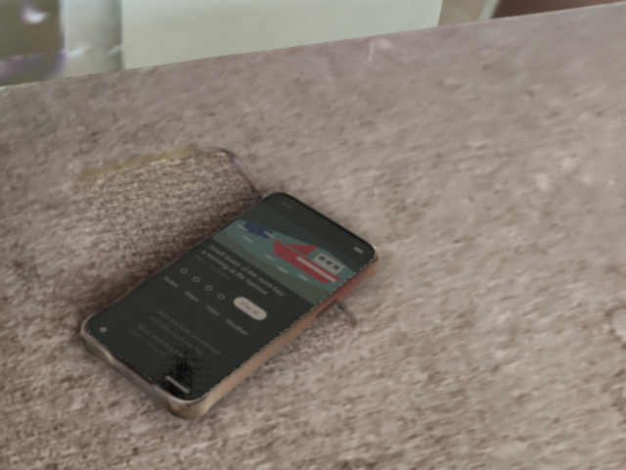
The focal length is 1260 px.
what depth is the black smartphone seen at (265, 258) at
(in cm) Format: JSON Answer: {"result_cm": 62.1}
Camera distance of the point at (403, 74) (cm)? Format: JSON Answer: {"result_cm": 77.5}
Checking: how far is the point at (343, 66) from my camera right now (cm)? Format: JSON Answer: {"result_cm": 77.4}
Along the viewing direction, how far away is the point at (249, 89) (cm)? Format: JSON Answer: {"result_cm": 74.4}
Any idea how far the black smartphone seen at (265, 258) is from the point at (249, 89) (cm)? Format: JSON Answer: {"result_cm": 15.8}
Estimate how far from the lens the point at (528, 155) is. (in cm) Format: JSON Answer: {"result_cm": 72.9}
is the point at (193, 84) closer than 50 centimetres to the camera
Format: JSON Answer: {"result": false}
